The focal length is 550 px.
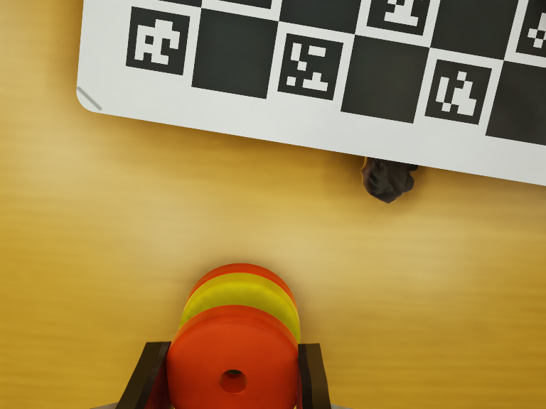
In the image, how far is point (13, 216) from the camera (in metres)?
0.177

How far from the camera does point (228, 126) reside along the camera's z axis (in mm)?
146

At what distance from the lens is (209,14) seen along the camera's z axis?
0.140 meters

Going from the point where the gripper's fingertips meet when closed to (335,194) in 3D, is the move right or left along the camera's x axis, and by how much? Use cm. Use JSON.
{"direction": "right", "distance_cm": 3.1}

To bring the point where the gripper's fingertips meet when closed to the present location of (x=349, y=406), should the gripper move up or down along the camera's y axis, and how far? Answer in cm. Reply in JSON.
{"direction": "down", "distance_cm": 2.6}

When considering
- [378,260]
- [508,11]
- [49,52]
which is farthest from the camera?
[378,260]

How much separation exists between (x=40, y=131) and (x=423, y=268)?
13.0 centimetres

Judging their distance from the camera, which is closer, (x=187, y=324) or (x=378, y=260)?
(x=187, y=324)

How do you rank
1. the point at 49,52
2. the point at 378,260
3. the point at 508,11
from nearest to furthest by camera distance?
1. the point at 508,11
2. the point at 49,52
3. the point at 378,260

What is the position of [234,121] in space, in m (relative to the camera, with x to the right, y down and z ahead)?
(-0.010, -0.022, 0.146)

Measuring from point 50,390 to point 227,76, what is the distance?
0.132 meters

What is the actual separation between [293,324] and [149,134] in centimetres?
7.3

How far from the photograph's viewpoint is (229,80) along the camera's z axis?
14.4 centimetres

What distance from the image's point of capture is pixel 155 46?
0.464ft

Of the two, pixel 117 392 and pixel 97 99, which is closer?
pixel 97 99

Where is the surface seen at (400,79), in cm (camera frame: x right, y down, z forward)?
(3.4, -3.3, 14.4)

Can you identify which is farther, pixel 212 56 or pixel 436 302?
pixel 436 302

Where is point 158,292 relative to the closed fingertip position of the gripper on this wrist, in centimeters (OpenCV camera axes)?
(-2.8, -1.8, 2.9)

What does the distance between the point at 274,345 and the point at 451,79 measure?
0.084m

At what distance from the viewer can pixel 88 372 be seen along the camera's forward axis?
0.194 m

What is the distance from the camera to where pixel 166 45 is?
14.1 centimetres

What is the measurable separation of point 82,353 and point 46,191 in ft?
0.195

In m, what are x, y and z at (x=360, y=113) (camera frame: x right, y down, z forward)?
(0.023, -0.024, 0.146)

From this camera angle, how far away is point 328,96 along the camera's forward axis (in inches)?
5.71

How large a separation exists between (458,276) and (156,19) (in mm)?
124

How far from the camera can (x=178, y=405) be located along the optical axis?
14.9 centimetres

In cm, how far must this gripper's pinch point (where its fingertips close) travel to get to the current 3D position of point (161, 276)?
4.5
